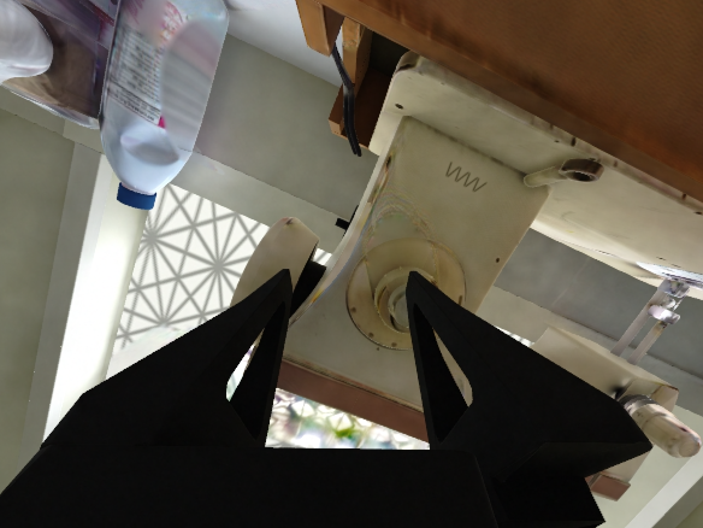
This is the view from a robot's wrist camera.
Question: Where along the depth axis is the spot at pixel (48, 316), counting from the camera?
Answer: Somewhere near 41.7 centimetres.

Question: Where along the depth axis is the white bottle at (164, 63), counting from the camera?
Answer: Somewhere near 22.9 centimetres.

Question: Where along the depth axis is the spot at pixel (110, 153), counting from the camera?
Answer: Somewhere near 25.1 centimetres.

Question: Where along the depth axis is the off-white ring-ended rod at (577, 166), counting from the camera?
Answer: Somewhere near 10.7 centimetres.

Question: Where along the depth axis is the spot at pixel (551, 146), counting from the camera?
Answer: Somewhere near 10.8 centimetres.

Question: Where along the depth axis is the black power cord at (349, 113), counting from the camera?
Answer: Somewhere near 18.1 centimetres.

